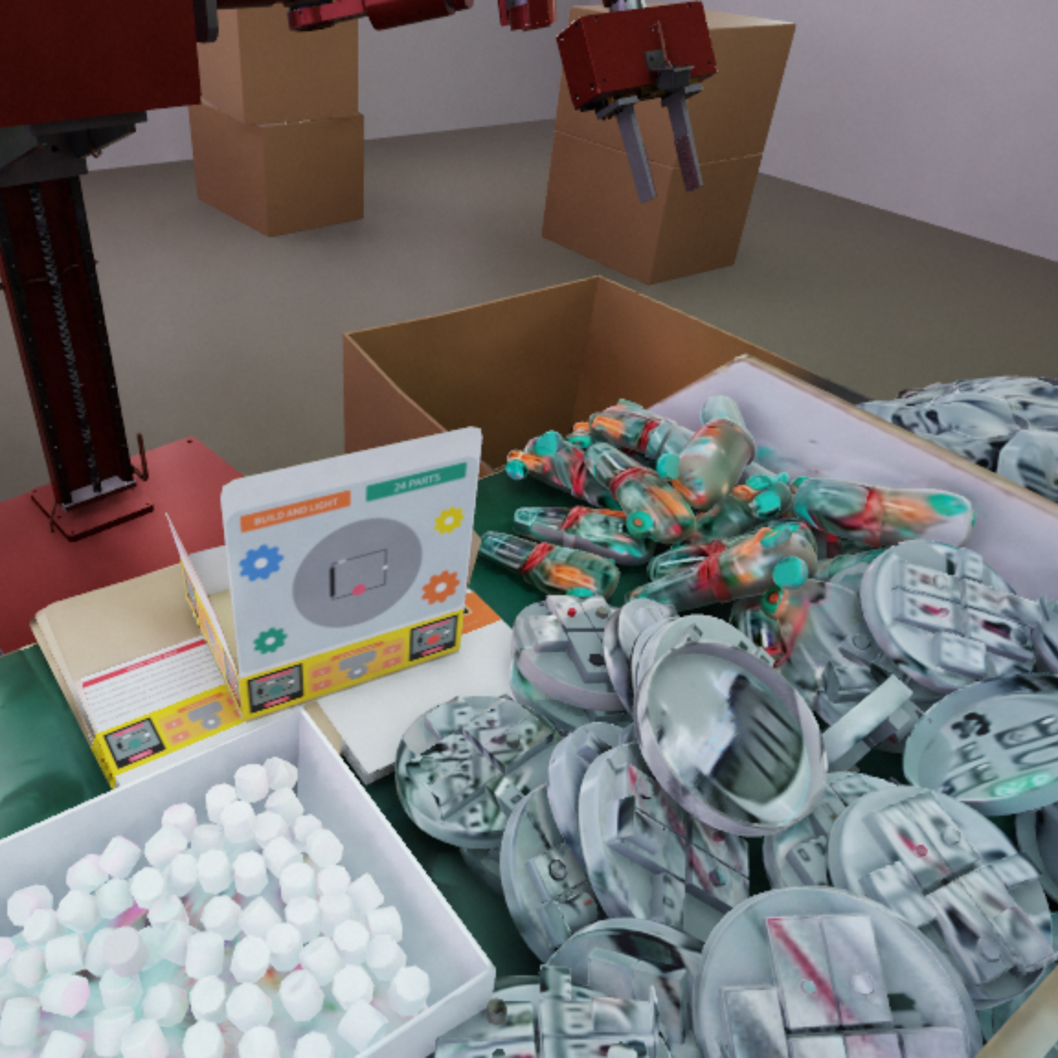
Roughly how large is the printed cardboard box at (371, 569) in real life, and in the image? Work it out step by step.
Actual size ≈ 22.0 cm
Opposite edges: (193, 612), (479, 544)
Size in pixels = √((479 - 193)² + (612 - 544)²) = 294 px
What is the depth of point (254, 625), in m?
0.563
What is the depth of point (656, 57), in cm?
89.2
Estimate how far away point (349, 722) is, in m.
0.611
